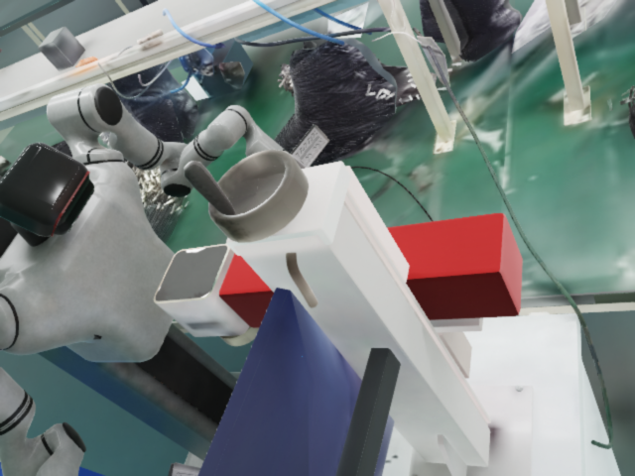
I'd like the distance from the camera to the grey box at 59,49. Tell me briefly.

Somewhere near 1.53 m.

The surface at 173,338: more than 0.5 m from the lens or not?

Yes.

camera to the surface at 168,204 distance pls
Answer in a sentence.

It's roughly 1.70 m from the lens.

How far does the surface at 153,377 lie from the point of view of this shot? Answer in a sentence.

It's roughly 1.22 m from the lens.

From this vantage point, how far off is the surface at 246,133? Tell me briefly.

Roughly 1.12 m.

For the surface at 25,276 and the surface at 153,314, which is farther from the camera? Answer in a sentence.

That would be the surface at 153,314.

